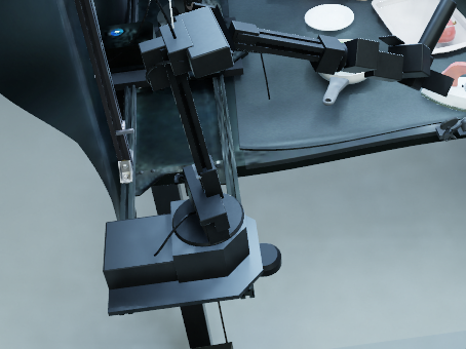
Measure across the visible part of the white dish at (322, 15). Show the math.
Real size ~ 10.0 cm
Opposite edges: (304, 17), (353, 17)
Size in the image = 353 - 304 = 49 px
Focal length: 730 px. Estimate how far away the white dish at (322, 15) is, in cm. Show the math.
Depth = focal length * real size / size in the image = 730 * 10.0 / 49 = 149.0 cm
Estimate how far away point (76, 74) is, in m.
1.04
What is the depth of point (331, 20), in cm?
151.0
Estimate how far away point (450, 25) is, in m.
1.38
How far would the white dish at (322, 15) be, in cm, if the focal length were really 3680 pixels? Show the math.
Depth = focal length * real size / size in the image = 3680 * 10.0 / 49 = 751.0 cm
